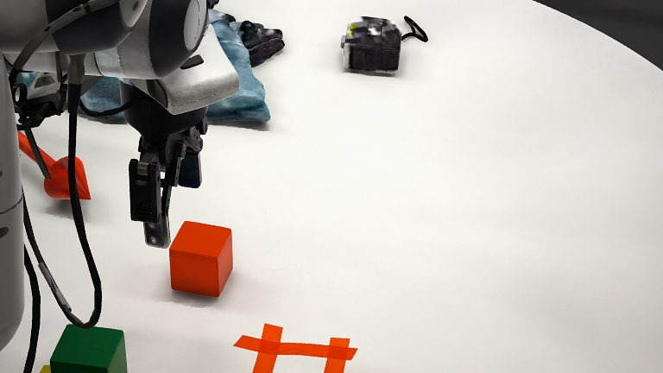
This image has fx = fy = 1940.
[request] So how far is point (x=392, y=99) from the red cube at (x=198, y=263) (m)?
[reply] roughly 0.40 meters
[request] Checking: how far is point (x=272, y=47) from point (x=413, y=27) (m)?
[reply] roughly 0.18 meters
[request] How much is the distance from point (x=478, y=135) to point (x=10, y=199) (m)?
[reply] roughly 1.09 meters
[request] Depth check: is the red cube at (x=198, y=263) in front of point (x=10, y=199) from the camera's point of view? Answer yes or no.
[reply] no
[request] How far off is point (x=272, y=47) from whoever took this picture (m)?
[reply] roughly 2.23 meters
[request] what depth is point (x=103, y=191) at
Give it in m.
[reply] roughly 2.02 meters
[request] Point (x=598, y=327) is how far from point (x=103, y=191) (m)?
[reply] roughly 0.54 meters
